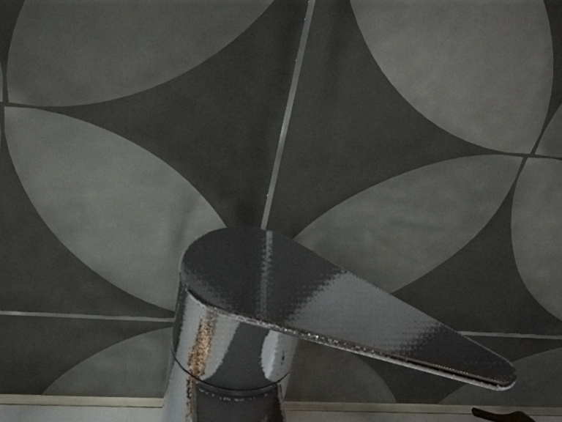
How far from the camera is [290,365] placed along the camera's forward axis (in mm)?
277

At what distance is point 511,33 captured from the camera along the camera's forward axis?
28.7cm

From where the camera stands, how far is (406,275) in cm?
36.1

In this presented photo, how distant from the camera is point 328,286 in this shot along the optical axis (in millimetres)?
261

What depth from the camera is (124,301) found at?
350 millimetres

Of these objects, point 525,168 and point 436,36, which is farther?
point 525,168

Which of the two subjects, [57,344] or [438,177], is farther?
[57,344]

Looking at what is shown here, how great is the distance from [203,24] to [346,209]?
0.361ft

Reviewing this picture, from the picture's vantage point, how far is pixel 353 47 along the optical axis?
28.3 centimetres

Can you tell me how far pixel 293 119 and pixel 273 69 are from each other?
2.4cm

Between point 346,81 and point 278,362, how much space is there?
114 mm

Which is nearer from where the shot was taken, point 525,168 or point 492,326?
point 525,168

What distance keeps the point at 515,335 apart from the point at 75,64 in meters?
0.272

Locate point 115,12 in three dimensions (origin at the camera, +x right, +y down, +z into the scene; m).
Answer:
(-0.060, -0.072, 0.263)

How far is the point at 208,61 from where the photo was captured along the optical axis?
27.9cm

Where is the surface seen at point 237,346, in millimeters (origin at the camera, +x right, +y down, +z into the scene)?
(-15, 47, 253)

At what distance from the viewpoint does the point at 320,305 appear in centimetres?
25.2
